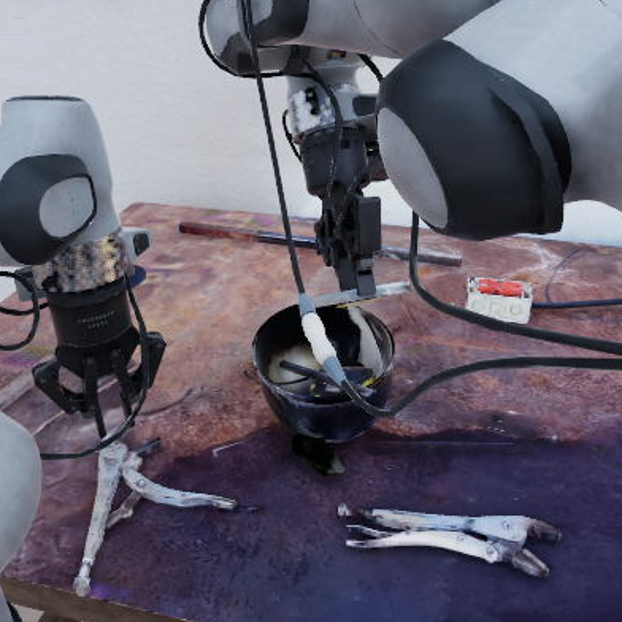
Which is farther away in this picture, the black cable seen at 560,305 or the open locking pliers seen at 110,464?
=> The black cable.
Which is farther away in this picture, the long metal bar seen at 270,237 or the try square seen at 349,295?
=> The long metal bar.
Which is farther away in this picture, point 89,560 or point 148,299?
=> Point 148,299.
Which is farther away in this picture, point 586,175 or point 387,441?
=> Point 387,441.
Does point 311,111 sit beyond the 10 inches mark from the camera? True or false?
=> True.
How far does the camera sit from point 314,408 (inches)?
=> About 30.1 inches.
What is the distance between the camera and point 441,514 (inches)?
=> About 29.1 inches.
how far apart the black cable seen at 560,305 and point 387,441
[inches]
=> About 16.4 inches.
